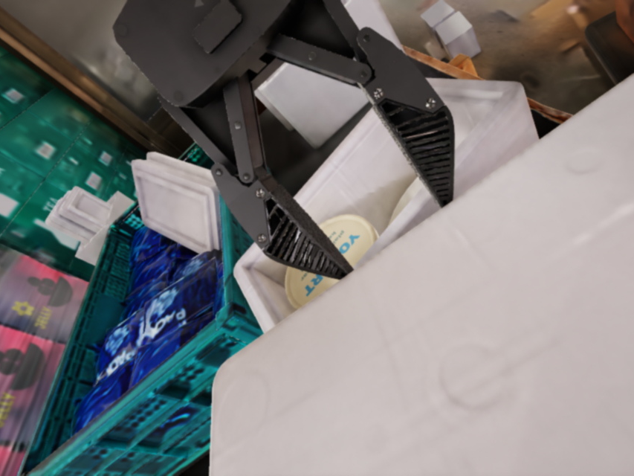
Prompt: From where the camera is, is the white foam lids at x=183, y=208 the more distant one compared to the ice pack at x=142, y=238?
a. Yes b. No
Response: b

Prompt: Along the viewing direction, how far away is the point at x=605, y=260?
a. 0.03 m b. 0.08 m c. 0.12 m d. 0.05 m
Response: c

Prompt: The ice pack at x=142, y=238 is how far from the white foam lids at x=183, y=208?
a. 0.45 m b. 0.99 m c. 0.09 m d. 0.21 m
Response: d

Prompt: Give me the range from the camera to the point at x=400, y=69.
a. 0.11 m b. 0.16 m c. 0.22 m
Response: b

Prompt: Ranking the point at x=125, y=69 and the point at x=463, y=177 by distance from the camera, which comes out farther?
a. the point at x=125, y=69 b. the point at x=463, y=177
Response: a

